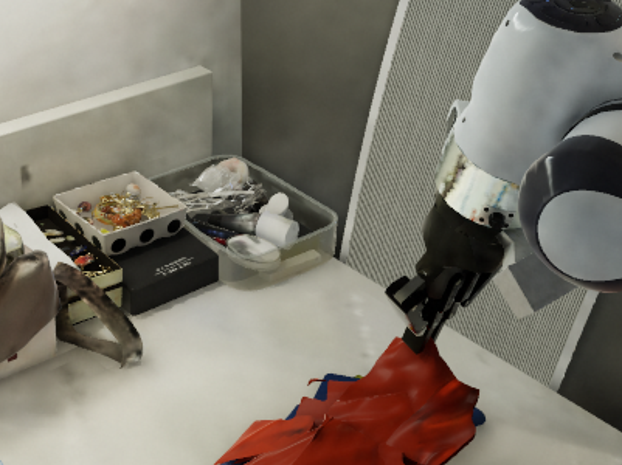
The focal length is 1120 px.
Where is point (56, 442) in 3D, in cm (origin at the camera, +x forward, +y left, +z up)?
(99.3, 22.4, -18.5)

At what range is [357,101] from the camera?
1190 millimetres

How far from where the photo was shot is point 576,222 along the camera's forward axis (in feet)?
2.258

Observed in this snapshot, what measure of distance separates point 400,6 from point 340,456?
1.415 ft

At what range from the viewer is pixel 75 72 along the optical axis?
1224 millimetres

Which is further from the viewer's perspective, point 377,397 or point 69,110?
point 69,110

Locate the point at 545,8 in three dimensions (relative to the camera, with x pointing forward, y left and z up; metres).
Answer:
(0.745, -0.157, 0.150)

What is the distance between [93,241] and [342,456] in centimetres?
40.7

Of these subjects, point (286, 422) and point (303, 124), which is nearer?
point (286, 422)

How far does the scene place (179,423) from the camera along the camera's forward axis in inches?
40.21

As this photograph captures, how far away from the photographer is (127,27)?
4.093 ft

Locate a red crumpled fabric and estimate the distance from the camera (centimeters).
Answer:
(359, 461), 92.6 centimeters

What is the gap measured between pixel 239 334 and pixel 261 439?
0.642ft

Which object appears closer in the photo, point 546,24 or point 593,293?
point 546,24

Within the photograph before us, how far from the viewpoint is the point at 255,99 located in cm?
133.9

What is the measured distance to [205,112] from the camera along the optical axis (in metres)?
1.350

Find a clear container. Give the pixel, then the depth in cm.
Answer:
(303,256), 123.4 cm

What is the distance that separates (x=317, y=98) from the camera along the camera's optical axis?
4.076 feet

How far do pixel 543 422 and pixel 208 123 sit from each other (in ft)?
1.829
